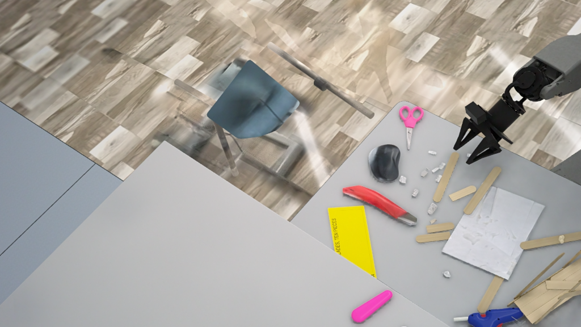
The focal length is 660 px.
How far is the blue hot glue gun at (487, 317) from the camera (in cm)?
129.7
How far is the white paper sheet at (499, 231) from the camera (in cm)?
140.2
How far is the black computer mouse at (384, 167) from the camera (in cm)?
166.7
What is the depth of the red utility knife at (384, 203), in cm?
160.2
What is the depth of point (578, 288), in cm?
133.8
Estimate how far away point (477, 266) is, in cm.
141.1
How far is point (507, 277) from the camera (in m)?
1.39
